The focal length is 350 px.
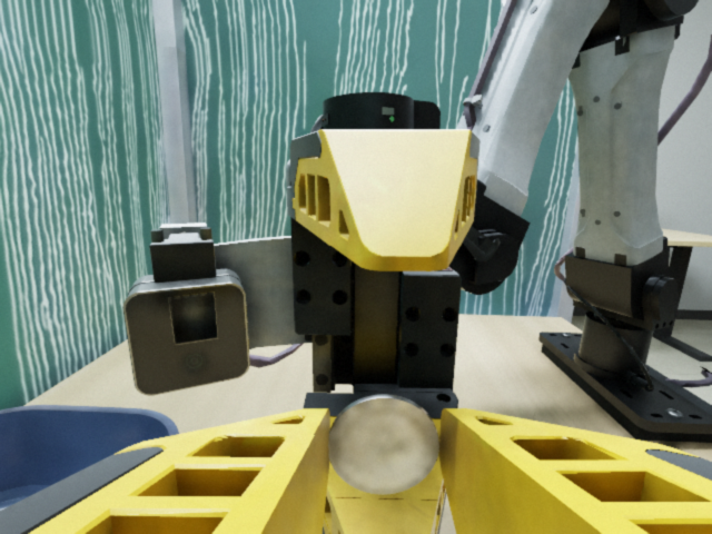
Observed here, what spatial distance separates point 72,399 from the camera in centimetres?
36.4

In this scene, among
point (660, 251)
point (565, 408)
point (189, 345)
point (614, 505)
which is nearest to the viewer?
point (614, 505)

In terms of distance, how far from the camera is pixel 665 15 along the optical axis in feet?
0.850

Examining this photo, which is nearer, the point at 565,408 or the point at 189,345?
the point at 189,345

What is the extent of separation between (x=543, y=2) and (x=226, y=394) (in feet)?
1.435

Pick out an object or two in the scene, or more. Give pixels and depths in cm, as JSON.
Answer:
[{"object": "silver coin", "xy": [393, 453], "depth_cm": 7.6}]

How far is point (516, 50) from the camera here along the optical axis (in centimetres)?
24.3

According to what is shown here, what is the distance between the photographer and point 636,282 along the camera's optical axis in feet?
1.104

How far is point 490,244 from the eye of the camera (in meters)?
0.223

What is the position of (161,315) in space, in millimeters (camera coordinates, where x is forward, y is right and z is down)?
(127, -70, 17)

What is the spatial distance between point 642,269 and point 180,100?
2.283 ft

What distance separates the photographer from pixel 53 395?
371 mm

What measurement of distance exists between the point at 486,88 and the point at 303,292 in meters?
0.210

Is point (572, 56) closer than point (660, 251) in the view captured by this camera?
Yes

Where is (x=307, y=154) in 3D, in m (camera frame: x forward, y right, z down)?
(0.093, -0.013, -0.030)

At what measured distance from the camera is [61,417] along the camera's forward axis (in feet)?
0.800

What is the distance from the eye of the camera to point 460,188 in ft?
0.226

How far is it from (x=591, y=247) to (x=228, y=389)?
0.412 meters
